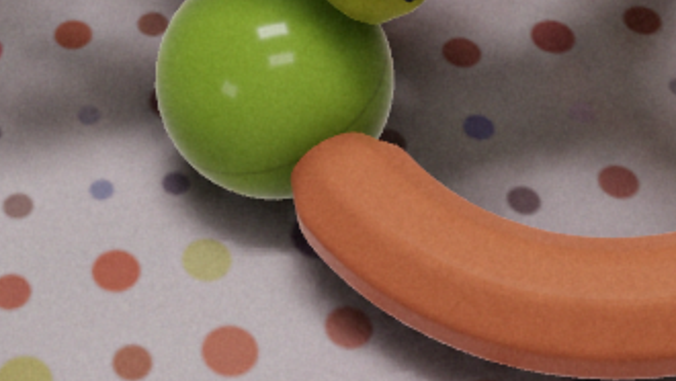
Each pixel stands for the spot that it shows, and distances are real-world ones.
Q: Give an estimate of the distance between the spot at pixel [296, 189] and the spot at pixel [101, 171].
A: 4.0 centimetres
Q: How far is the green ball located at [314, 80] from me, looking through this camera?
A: I'd say 24.3 centimetres.
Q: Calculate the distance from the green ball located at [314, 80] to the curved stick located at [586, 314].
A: Estimated: 4.9 centimetres.
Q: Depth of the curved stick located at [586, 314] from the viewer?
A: The curved stick located at [586, 314] sits about 22.7 centimetres away.
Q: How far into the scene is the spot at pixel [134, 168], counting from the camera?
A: About 27.1 centimetres from the camera.
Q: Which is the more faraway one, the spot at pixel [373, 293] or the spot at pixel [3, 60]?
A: I think the spot at pixel [3, 60].
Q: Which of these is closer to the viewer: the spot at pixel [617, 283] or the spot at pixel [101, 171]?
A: The nearer one is the spot at pixel [617, 283].
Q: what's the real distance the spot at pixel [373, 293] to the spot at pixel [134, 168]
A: roughly 5.1 centimetres
